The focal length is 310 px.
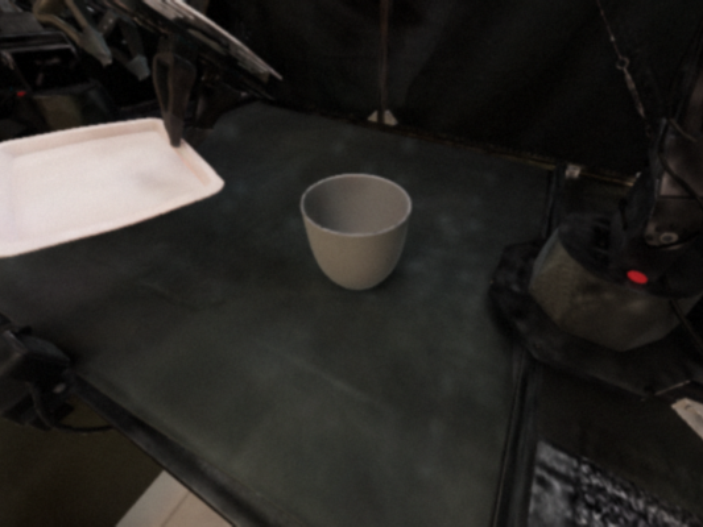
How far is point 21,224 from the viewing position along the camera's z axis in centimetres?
24.6

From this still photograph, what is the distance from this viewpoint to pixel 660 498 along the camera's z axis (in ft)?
0.732

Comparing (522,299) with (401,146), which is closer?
(522,299)

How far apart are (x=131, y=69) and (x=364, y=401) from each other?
1.727ft

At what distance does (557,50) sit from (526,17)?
0.081 meters

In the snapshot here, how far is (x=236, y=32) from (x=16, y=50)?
0.476 metres

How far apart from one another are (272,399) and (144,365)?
0.462 feet

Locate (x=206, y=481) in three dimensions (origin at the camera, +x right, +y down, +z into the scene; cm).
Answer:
(-11.3, 17.5, 25.6)

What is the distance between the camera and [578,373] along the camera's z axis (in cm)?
25.7

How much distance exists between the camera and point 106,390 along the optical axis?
0.314 meters

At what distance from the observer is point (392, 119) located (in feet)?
2.500

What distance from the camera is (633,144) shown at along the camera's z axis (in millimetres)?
542

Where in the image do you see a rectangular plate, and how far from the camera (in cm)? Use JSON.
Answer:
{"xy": [40, 206], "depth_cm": 26.4}

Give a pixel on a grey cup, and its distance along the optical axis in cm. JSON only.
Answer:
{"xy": [373, 208], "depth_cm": 40.9}

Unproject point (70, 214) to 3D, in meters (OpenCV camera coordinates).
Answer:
(-0.212, -0.038, 0.255)

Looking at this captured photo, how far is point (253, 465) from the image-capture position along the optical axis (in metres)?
0.261

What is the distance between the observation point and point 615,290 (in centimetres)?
23.5

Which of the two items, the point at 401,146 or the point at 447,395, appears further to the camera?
the point at 401,146

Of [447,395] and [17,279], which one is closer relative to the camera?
[447,395]
